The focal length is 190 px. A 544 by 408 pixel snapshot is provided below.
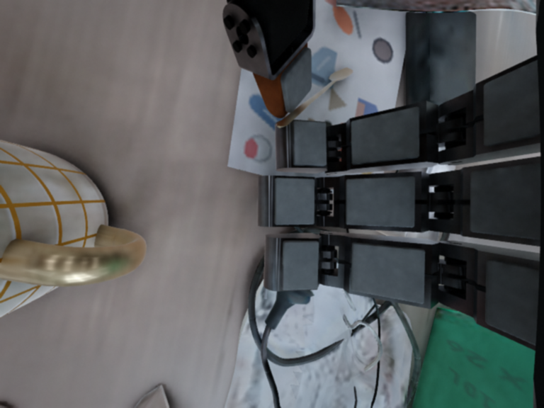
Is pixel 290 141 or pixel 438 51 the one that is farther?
pixel 438 51

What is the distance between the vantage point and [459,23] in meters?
0.20

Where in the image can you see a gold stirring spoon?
(341, 74)

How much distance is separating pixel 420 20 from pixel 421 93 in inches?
2.84

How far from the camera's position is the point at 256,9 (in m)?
0.07

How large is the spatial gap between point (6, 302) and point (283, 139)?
0.14 m

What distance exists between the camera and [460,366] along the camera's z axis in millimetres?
200

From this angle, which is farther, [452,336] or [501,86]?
[452,336]

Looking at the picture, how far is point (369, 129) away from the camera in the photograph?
0.351 feet

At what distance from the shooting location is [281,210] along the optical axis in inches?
4.03

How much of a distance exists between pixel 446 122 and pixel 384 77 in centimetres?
14.1

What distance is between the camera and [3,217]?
6.5cm

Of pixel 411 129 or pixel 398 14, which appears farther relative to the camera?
pixel 398 14

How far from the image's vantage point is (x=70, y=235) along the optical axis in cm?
9.2

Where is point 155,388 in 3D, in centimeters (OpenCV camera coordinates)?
(-8.7, 13.8, 14.0)

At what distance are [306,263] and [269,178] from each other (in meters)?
0.05

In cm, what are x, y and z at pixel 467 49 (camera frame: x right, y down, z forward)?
(21.3, -16.9, 20.5)

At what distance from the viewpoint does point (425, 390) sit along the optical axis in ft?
0.73
